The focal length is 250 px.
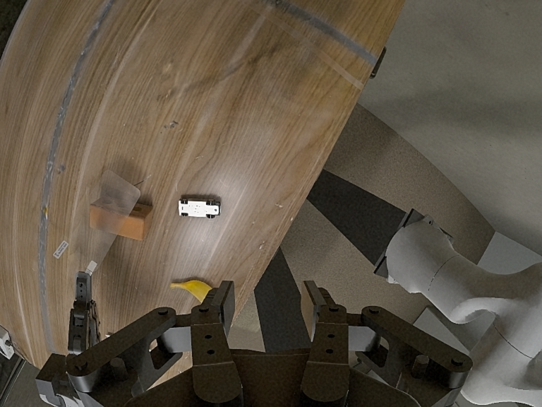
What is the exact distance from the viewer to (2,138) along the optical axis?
28.4 centimetres

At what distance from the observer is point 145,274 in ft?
1.405

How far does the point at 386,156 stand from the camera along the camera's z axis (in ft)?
4.551

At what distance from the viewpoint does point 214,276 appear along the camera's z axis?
0.453 m

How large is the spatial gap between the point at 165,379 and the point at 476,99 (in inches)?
49.30

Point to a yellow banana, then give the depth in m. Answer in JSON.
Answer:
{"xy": [195, 285], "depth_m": 0.426}

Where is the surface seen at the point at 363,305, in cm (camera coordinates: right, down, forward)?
(72.2, 80.0, 174.1)

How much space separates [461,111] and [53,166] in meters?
1.167

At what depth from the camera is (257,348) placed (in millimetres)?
1703

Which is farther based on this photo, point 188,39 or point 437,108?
point 437,108

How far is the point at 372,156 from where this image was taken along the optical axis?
53.99 inches

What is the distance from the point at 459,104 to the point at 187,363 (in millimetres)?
1151

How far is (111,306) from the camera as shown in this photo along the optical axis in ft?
1.437

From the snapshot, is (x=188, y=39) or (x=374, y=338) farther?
(x=188, y=39)

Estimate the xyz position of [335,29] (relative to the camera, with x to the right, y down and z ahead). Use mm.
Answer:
(113, -304, 349)

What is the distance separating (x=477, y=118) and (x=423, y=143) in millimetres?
641

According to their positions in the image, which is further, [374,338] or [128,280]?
[128,280]

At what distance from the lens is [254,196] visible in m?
0.418
